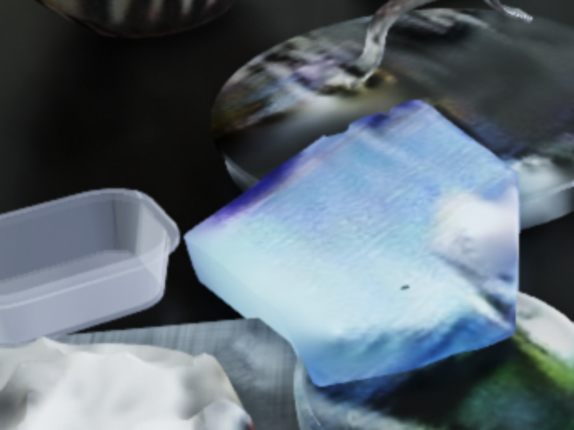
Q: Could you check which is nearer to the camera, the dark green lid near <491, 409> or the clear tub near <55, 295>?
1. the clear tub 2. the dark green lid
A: 2.
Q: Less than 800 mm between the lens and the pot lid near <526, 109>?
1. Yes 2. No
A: 1.
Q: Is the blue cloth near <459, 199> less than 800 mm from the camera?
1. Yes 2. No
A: 1.
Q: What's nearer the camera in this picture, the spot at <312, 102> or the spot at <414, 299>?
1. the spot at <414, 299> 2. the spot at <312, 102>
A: 1.
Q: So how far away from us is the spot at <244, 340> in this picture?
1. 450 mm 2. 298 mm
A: 1.
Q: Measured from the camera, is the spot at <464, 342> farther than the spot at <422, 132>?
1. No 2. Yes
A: 1.
